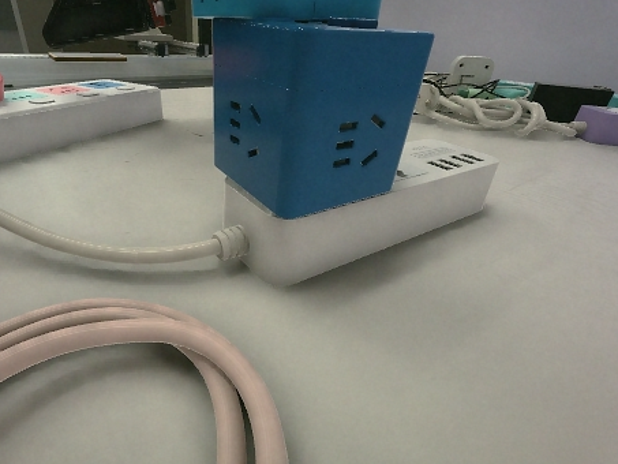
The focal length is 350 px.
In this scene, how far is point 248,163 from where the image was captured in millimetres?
130

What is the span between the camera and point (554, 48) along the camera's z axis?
0.69 metres

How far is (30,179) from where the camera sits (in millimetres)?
194

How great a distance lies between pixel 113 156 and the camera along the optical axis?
0.792 feet

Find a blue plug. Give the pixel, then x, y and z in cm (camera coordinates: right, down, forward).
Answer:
[317, 145], at (0.2, -2.8, 11.4)

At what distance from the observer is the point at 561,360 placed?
13.0 cm

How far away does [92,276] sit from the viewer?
5.09 inches

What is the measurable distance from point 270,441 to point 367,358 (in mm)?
52

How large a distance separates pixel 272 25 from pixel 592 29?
2.519 ft

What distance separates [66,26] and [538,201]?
0.36 metres

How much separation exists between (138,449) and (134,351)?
1.21 inches

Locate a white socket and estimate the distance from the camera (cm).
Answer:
(449, 194), 19.2 cm

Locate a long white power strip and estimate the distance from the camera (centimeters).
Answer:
(21, 134), 21.3 centimeters

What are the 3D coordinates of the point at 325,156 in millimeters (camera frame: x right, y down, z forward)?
(5, -25, 118)

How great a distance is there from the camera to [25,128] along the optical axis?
0.706 ft

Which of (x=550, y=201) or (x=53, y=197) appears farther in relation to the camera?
(x=550, y=201)

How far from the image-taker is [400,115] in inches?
5.24

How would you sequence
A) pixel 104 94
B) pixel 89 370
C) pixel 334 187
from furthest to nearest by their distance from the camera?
pixel 104 94 > pixel 334 187 > pixel 89 370

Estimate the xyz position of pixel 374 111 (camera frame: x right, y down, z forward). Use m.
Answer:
(0.021, -0.041, 0.123)

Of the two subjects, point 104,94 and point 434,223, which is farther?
point 104,94
